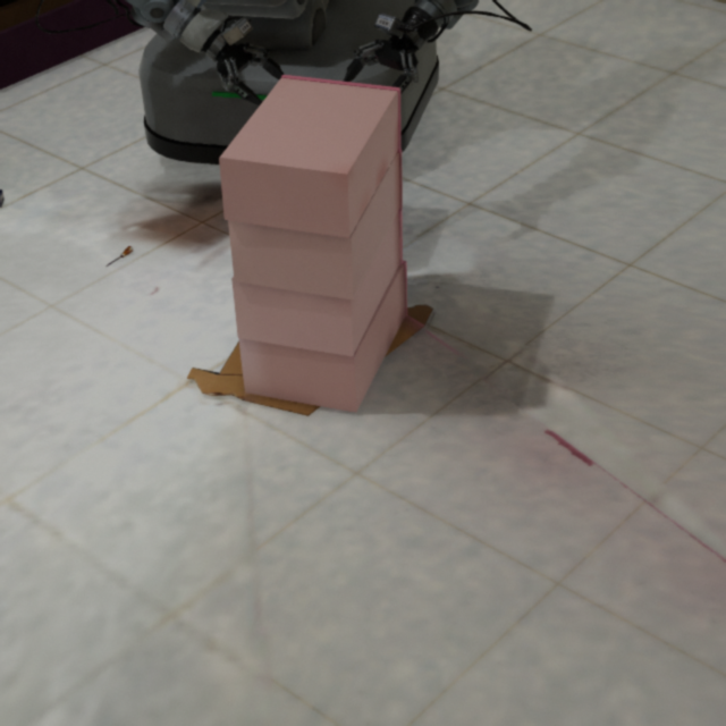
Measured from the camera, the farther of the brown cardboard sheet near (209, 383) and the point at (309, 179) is the brown cardboard sheet near (209, 383).
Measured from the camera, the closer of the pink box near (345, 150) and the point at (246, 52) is the pink box near (345, 150).
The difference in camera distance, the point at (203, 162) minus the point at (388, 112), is 0.73 m.
